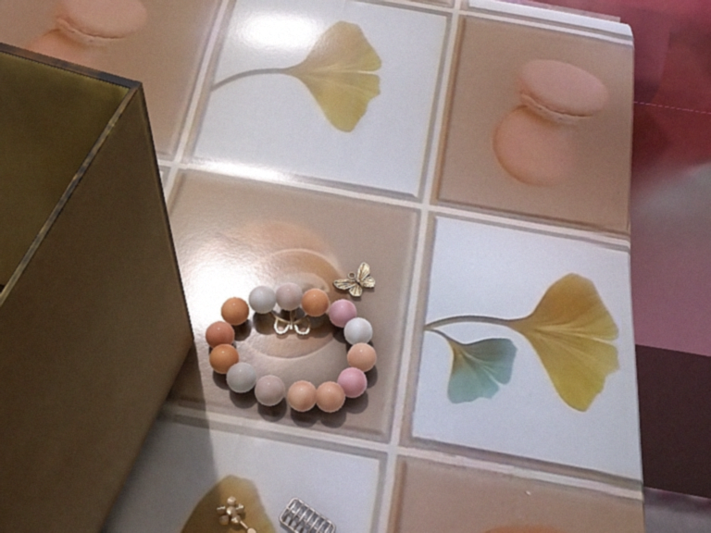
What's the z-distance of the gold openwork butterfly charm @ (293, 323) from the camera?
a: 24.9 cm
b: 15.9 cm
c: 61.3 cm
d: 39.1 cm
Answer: a: 24.9 cm
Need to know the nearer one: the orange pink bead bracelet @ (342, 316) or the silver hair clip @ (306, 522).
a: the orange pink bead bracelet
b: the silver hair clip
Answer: b: the silver hair clip
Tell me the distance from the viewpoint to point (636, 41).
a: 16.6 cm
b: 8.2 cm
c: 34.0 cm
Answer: c: 34.0 cm
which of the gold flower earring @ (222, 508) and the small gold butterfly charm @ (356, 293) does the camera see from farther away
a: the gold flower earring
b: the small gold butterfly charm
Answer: b: the small gold butterfly charm
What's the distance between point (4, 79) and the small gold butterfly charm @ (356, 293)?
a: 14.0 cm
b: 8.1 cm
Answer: a: 14.0 cm
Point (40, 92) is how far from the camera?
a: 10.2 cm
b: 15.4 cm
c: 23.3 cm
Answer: b: 15.4 cm
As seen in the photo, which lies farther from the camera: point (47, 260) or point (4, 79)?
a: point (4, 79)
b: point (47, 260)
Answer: a: point (4, 79)
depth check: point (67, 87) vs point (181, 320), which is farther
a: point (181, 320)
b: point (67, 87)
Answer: a: point (181, 320)
